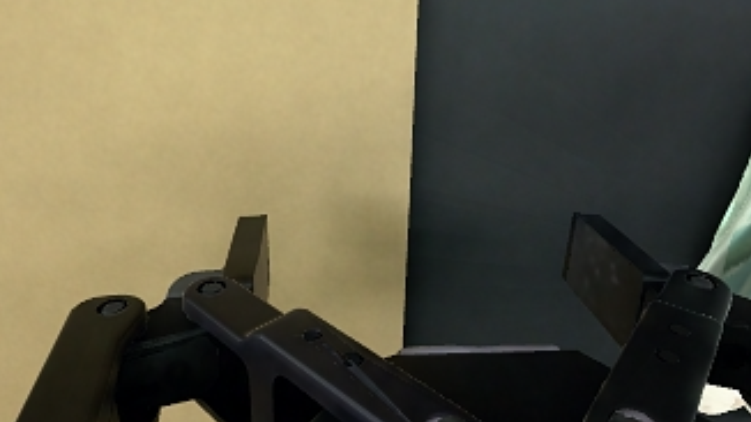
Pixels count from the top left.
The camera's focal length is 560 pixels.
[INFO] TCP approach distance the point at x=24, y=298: 3.0 cm
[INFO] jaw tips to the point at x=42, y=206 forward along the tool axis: 3.0 cm
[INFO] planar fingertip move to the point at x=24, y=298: left: 13.8 cm, then down: 4.0 cm
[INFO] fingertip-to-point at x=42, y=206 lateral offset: left: 12.4 cm
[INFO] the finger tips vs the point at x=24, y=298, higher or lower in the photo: higher
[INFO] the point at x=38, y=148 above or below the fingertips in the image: above
